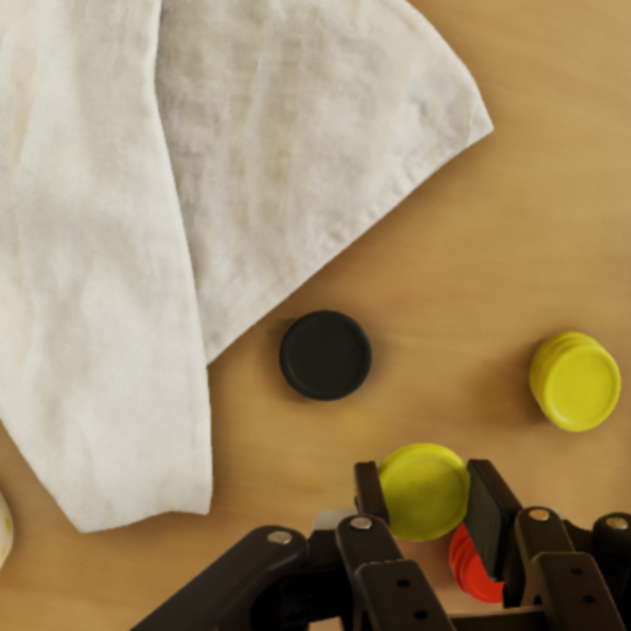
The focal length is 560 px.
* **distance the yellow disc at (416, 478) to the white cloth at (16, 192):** 153 mm.
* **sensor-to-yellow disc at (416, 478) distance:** 157 mm.
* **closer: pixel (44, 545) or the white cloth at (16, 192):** The white cloth at (16, 192).
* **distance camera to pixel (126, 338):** 173 mm.
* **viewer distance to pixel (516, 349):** 194 mm.
